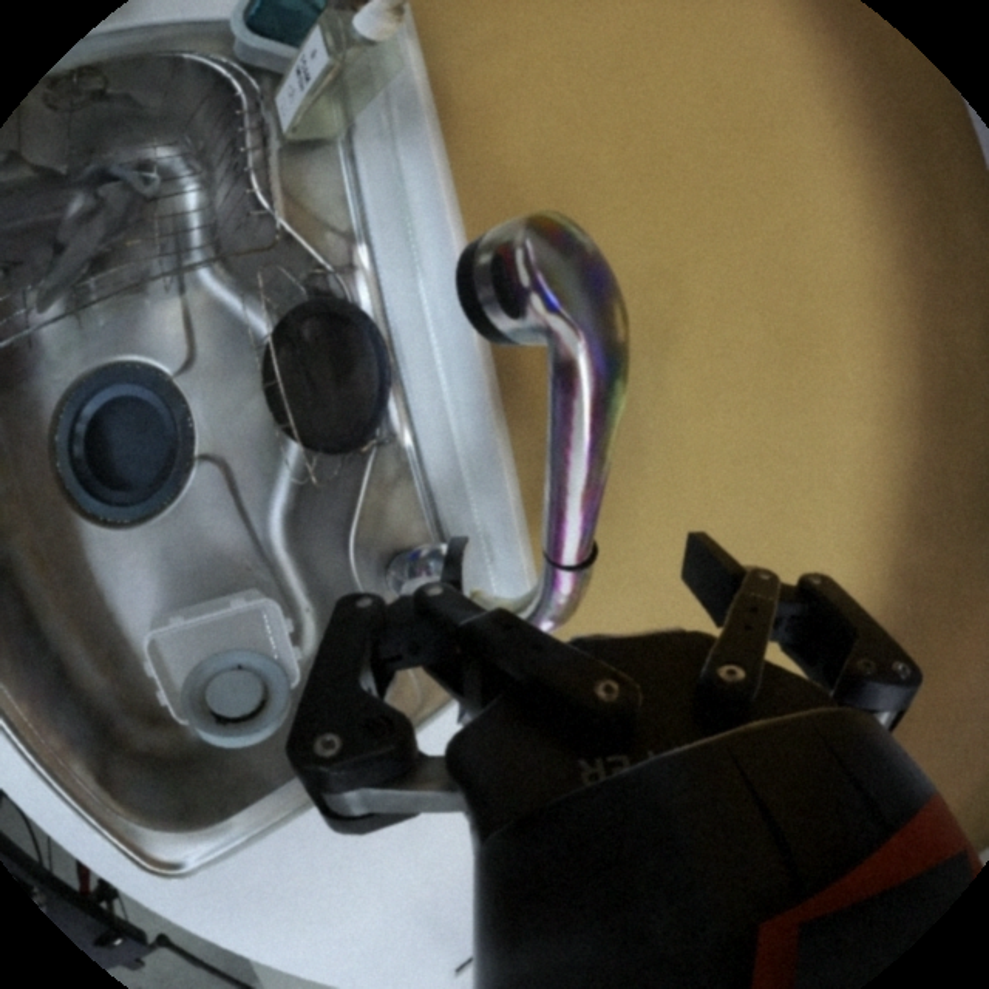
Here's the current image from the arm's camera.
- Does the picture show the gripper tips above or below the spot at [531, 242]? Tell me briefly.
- In the picture, the gripper tips are below the spot at [531, 242].
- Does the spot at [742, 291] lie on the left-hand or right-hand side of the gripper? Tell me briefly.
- Right, no doubt.
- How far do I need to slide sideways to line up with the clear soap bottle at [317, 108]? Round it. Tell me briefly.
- Roughly 18cm left.
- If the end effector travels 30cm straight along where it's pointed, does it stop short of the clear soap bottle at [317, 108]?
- Nope
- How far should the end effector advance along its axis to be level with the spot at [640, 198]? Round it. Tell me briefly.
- About 13cm along the axis.
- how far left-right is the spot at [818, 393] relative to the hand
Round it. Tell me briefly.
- Around 17cm right.
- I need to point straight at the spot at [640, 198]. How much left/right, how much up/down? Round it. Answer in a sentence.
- It needs 7cm right and 19cm up.
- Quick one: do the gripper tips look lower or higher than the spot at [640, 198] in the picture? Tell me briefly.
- The gripper tips are lower in the picture.
